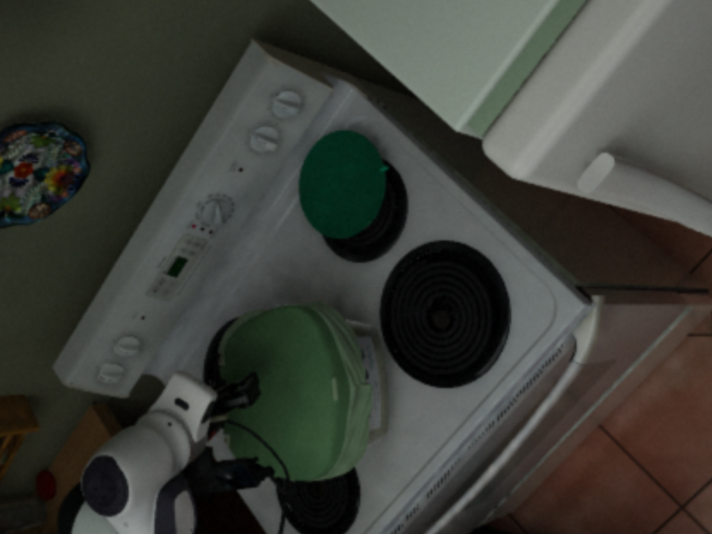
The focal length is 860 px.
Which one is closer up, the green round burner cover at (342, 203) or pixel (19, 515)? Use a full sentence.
Out of the green round burner cover at (342, 203) and pixel (19, 515), closest to the camera is the green round burner cover at (342, 203).
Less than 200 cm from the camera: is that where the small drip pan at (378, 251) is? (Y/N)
Y
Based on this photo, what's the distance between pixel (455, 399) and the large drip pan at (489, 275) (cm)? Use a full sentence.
The distance from pixel (455, 399) to the large drip pan at (489, 275) is 21 cm.
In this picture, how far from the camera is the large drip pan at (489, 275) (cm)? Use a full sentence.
Looking through the camera, the large drip pan at (489, 275) is about 141 cm away.
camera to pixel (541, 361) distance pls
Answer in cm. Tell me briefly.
The distance from the camera to pixel (541, 361) is 141 cm.
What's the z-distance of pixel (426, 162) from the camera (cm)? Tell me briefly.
The picture puts pixel (426, 162) at a depth of 148 cm.
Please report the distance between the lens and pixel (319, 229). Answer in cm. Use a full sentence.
From where the picture was taken, pixel (319, 229) is about 158 cm away.
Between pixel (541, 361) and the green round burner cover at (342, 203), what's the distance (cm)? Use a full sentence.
Measured point to point, pixel (541, 361) and the green round burner cover at (342, 203) are 44 cm apart.
